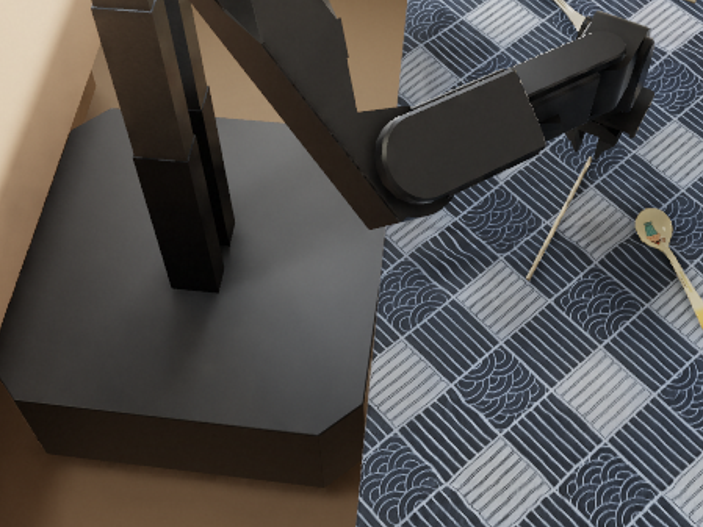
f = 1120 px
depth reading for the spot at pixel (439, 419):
3.8 feet
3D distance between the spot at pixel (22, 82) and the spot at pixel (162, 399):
1.9 feet
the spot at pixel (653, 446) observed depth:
3.8 feet
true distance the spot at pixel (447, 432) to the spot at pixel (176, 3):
2.2 feet
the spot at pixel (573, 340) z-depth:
4.0 feet
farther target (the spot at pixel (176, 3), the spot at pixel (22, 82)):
the spot at pixel (22, 82)
